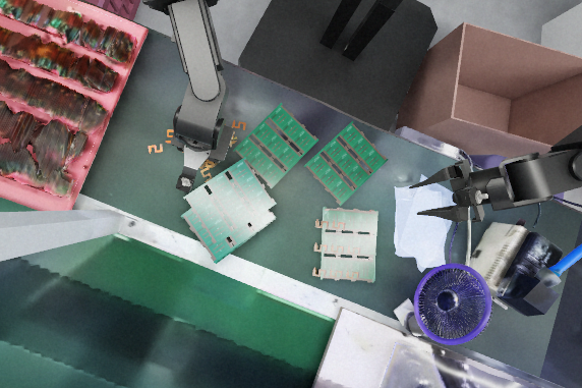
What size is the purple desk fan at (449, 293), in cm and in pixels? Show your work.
Real size ~ 13.8 cm
Edges: (442, 264), (462, 343)
Size in pixels = sqrt((462 - 442)**2 + (343 - 264)**2) = 81 px
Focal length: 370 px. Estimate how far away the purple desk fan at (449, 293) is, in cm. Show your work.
Depth = focal length * real size / size in pixels = 370 * 13.8 / 81 = 63.0 cm
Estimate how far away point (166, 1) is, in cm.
53.7
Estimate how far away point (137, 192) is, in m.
0.75
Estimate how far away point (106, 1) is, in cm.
128.5
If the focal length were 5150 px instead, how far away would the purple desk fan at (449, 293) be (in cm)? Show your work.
Depth = focal length * real size / size in pixels = 5150 * 13.8 / 81 = 877.4 cm
